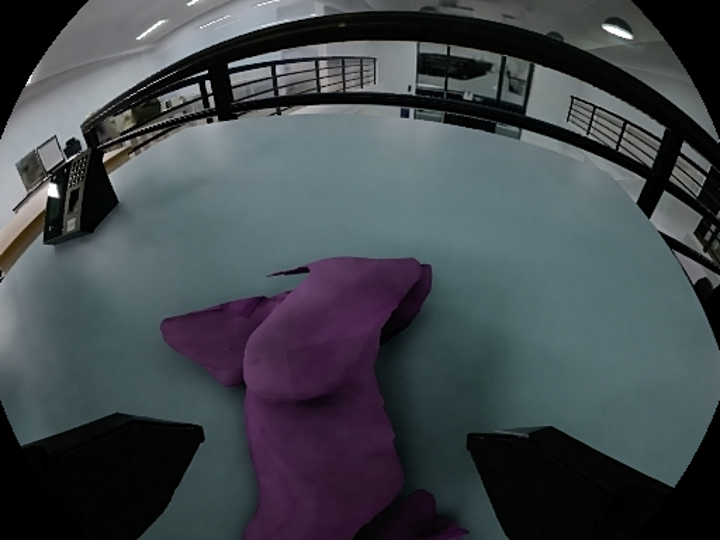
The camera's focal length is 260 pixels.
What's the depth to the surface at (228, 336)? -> 12.3 cm.
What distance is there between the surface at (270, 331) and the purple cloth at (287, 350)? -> 1.1 cm.
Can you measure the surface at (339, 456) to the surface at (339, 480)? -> 1.0 cm.
